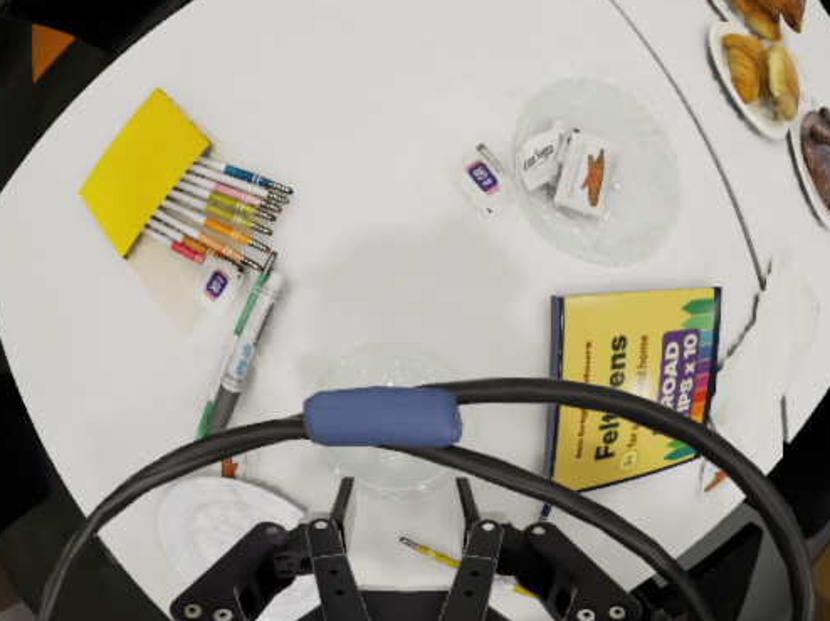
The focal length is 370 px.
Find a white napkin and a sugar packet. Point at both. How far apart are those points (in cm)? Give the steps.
White napkin: pixel (746, 415), depth: about 25.5 cm
Sugar packet: pixel (472, 172), depth: about 24.4 cm
Gap in the image plane: about 36.1 cm
Depth gap = 25.5 - 24.4 = 1.1 cm
Straight-line distance = sqrt(gap in the image plane^2 + depth gap^2) = sqrt(36.1^2 + 1.1^2) = 36.1 cm
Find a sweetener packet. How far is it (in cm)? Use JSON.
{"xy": [541, 165], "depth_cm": 23.6}
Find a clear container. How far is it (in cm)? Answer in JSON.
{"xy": [654, 192], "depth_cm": 21.7}
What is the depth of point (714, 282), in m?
0.255
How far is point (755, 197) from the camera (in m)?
0.250
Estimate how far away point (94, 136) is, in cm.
24.3
